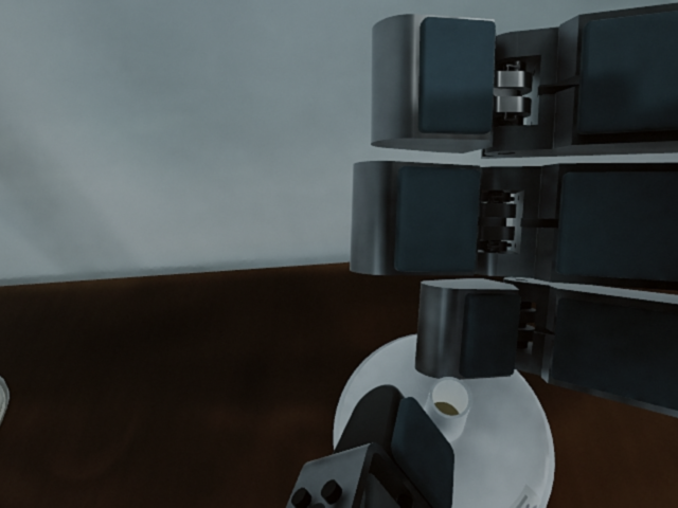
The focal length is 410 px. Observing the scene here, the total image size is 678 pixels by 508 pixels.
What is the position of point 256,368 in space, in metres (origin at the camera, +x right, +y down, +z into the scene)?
(-0.046, 0.065, 0.232)

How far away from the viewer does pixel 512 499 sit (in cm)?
12.7

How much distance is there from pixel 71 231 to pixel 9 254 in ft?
0.201

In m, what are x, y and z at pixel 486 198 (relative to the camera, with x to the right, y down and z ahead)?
(0.036, -0.014, 0.102)

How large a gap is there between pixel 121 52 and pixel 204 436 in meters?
0.185

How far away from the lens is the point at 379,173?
8.7 centimetres

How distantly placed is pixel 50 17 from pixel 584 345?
219 mm

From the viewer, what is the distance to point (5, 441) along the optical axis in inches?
8.79

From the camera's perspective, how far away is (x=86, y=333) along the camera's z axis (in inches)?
10.24

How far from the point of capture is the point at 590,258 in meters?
0.088

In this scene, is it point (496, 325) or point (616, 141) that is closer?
point (616, 141)

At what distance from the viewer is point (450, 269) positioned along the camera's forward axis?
0.292 feet

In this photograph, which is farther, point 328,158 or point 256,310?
point 256,310

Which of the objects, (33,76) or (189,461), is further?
(189,461)

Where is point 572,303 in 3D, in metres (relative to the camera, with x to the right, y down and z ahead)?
(0.060, 0.013, 0.107)

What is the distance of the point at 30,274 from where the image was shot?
0.996ft

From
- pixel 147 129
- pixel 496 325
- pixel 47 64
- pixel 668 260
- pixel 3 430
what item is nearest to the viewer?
pixel 668 260

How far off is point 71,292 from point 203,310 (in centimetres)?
10.1

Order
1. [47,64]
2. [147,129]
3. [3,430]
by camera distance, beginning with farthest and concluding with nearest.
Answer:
1. [3,430]
2. [147,129]
3. [47,64]

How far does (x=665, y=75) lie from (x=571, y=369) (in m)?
0.070

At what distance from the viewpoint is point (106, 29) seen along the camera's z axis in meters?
0.166

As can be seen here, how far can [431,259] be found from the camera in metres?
0.088

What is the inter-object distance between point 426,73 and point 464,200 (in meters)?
0.027
